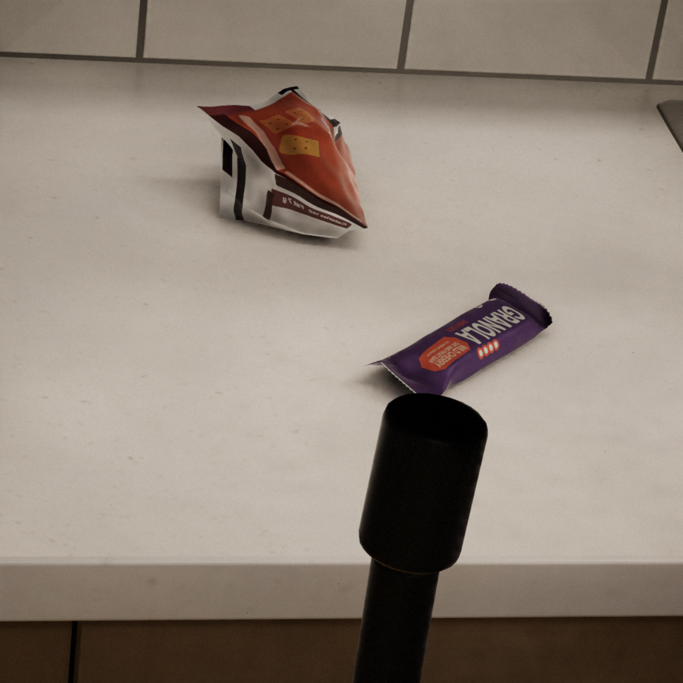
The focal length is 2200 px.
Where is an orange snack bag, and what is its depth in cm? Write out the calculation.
Pixel: (286, 184)
Endpoints: (268, 99), (295, 232)
Size in the image = sqrt((295 - 268)^2 + (232 - 99)^2) = 136 px
Physical size: about 9.1 cm
Depth = focal length * physical size / size in the image = 2200 * 9.1 / 136 = 147.2 cm
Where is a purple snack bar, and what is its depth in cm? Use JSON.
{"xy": [420, 371], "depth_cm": 130.0}
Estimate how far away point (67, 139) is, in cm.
153.6
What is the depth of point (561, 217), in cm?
152.3
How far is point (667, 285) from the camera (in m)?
1.456
